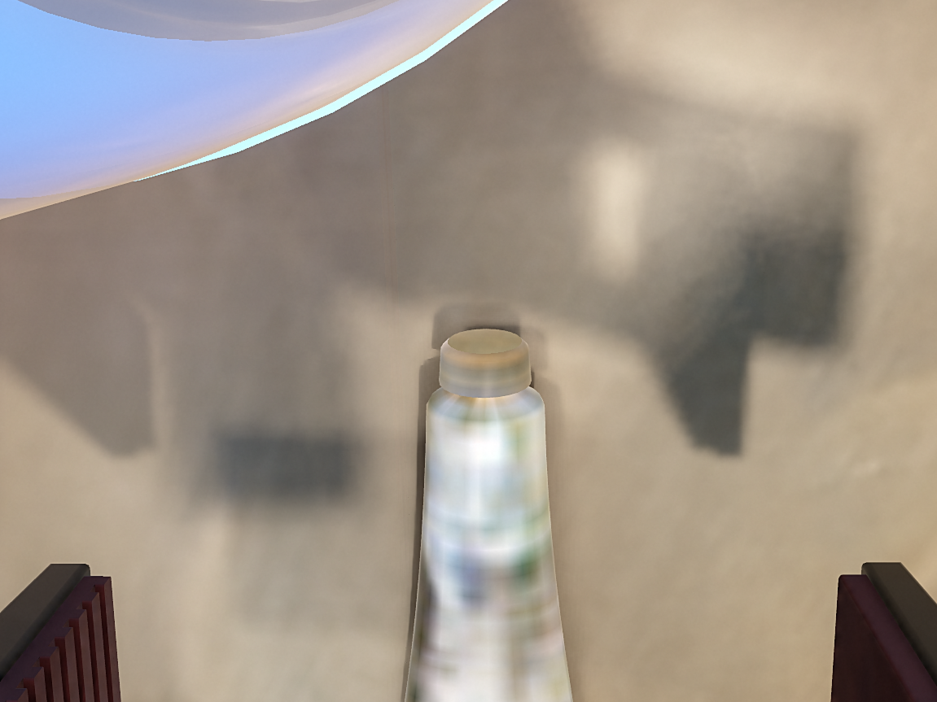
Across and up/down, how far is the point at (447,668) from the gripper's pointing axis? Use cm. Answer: Left: 0.7 cm, down: 2.9 cm.
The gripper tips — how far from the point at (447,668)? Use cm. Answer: 4.7 cm.
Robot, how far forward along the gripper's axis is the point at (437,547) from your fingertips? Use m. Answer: 0.029 m.
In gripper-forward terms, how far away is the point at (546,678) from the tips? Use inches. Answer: 1.5 in.
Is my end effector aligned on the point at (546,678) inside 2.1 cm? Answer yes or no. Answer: No.
